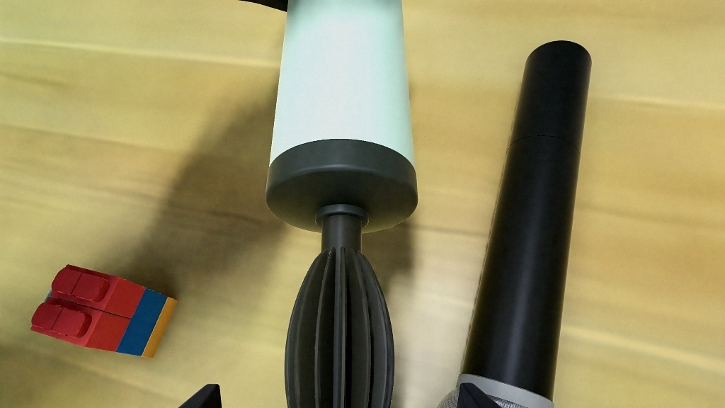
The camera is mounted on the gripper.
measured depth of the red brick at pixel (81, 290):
0.182 meters.
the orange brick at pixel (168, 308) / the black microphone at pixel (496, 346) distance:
0.171 meters.
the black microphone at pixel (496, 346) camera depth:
0.157 meters.
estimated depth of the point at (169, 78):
0.311 meters.
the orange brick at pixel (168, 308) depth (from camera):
0.223 meters.
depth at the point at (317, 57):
0.132 meters.
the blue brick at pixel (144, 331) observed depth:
0.208 meters.
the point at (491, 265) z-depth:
0.179 meters.
